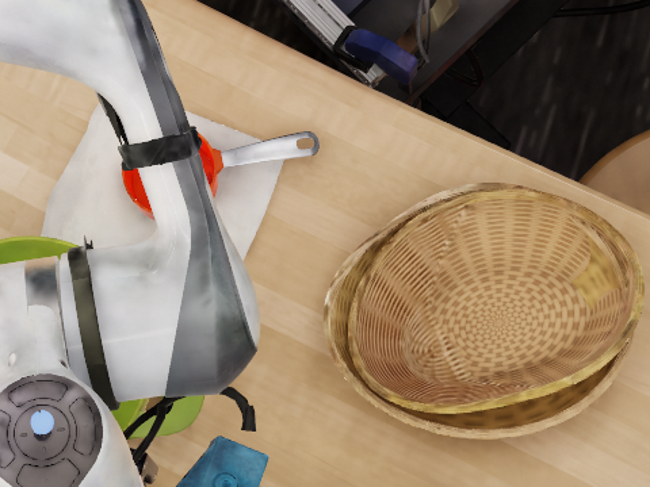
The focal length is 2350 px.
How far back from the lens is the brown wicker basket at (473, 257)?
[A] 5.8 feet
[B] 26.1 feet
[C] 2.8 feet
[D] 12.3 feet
A
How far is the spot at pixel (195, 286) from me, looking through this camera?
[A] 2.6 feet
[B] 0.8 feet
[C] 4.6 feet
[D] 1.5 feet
C
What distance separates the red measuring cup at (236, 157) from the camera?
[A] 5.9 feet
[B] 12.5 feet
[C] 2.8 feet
A
